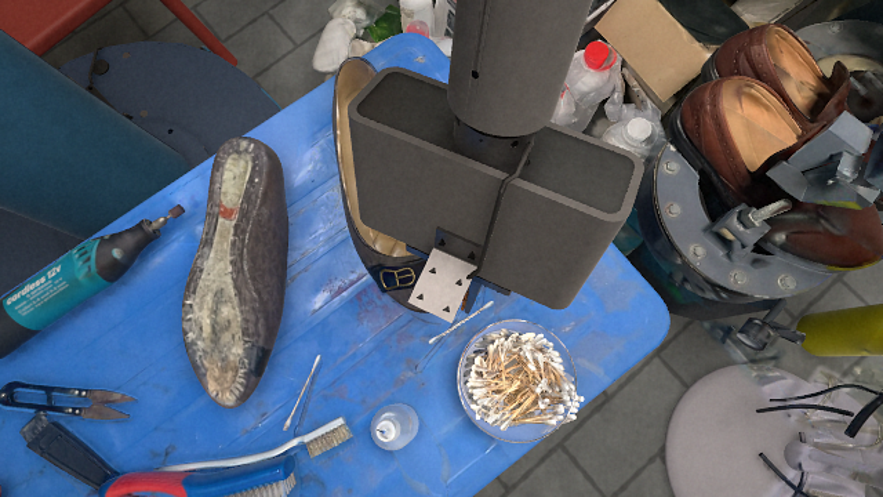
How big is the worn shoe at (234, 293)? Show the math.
True span ≈ 22.9 cm
Edges: (213, 401), (265, 143)
Apparent span = √((265 − 213)² + (401 − 143)²) = 263 px
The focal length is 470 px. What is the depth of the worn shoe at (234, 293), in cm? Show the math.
Depth = focal length × true span ÷ apparent span = 470 × 22.9 ÷ 263 = 40.9 cm
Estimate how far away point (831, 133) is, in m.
0.40
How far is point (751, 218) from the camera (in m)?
0.50
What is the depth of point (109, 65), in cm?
78.7
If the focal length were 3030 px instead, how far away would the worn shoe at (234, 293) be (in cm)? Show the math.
Depth = focal length × true span ÷ apparent span = 3030 × 22.9 ÷ 263 = 263.8 cm
